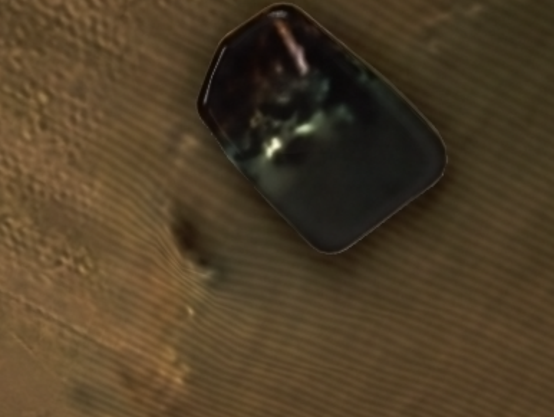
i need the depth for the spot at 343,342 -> about 11 inches
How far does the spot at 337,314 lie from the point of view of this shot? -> about 11 inches
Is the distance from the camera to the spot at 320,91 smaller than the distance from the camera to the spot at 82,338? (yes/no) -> yes
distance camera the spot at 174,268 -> about 11 inches
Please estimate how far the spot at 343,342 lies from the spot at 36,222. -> about 5 inches
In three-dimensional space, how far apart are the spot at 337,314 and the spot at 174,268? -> about 2 inches
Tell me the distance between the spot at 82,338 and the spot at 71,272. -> about 1 inch
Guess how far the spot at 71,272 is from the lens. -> about 11 inches
